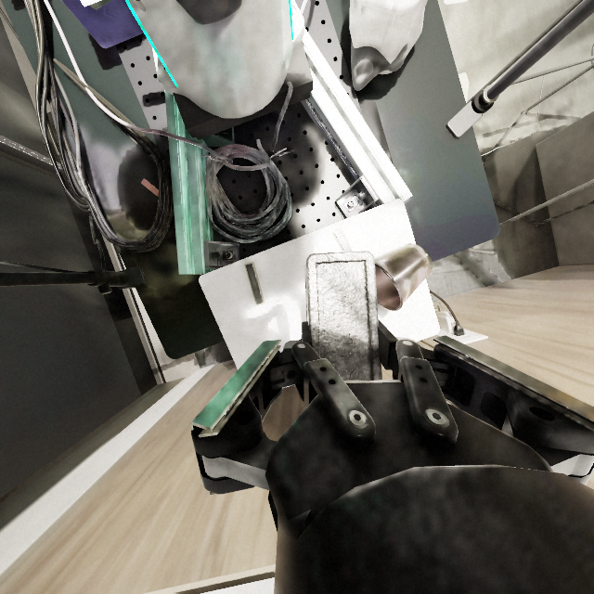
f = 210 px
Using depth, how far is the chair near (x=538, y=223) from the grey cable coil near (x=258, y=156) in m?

approximately 1.430 m

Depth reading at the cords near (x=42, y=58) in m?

approximately 0.297 m

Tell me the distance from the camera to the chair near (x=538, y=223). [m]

approximately 1.001 m

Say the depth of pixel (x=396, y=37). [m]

approximately 0.250 m

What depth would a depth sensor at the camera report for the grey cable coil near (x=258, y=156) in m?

approximately 0.294 m

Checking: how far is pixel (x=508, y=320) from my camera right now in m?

approximately 0.650 m

